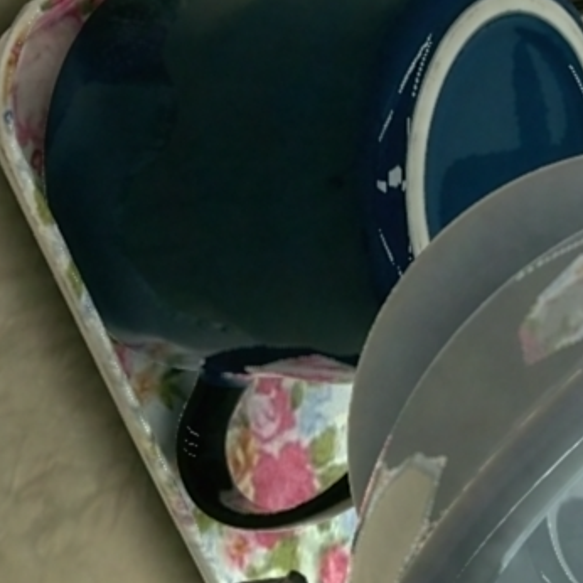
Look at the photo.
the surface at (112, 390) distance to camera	32.5 cm
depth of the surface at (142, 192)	29.4 cm
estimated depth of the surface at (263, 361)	30.4 cm
